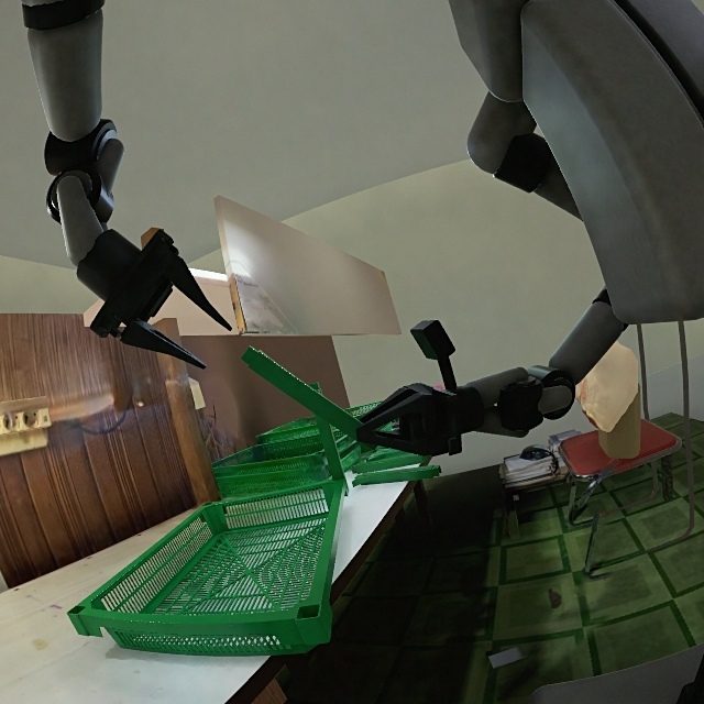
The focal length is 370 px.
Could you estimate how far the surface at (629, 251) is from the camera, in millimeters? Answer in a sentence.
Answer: Its depth is about 216mm.
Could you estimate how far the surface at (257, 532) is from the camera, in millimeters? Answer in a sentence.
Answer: Its depth is about 532mm.
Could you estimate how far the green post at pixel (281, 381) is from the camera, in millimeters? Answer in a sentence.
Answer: Its depth is about 358mm.
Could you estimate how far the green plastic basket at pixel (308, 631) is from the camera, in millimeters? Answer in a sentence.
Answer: Its depth is about 206mm.
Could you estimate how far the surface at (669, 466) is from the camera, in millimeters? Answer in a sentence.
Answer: Its depth is about 1088mm.
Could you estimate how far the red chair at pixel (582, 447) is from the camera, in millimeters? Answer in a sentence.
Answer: Its depth is about 1108mm.
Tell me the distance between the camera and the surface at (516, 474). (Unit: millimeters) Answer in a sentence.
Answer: The surface at (516, 474) sits about 1398mm away.
